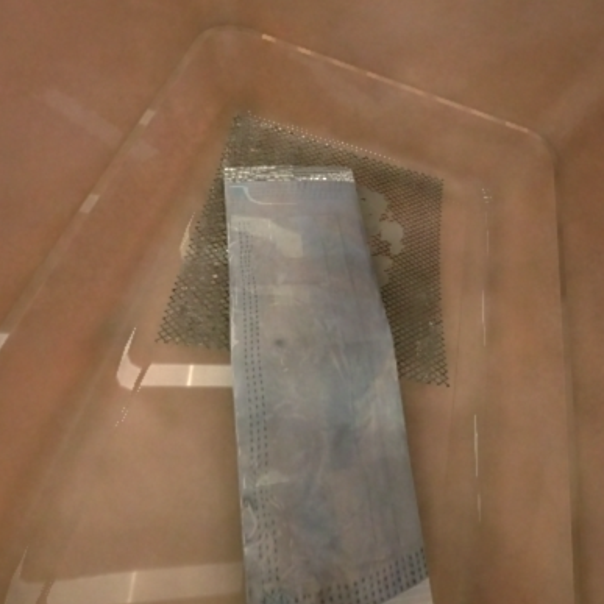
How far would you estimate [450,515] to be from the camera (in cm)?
12.9

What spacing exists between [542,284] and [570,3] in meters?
0.108

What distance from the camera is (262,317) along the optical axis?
0.133 metres

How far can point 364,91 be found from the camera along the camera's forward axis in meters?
0.156

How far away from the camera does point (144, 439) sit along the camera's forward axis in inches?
5.28

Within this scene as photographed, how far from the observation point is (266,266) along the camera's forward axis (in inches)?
5.69

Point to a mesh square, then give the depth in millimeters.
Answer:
[380,203], 174 millimeters

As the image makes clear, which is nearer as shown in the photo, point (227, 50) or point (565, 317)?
point (565, 317)

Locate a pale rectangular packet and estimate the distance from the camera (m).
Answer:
[320, 562], 0.108 m

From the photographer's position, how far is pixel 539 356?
12.1 cm

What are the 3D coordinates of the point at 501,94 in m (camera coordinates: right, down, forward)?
(0.098, -0.100, 0.138)

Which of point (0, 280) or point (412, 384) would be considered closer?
point (0, 280)

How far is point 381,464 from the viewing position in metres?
0.119

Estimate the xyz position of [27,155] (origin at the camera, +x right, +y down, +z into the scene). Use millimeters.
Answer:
(-70, -40, 97)

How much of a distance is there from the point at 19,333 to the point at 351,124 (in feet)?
0.550

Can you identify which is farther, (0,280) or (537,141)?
(537,141)

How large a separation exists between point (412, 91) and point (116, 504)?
0.211 metres

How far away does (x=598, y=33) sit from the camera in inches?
4.23

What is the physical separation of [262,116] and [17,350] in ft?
0.511
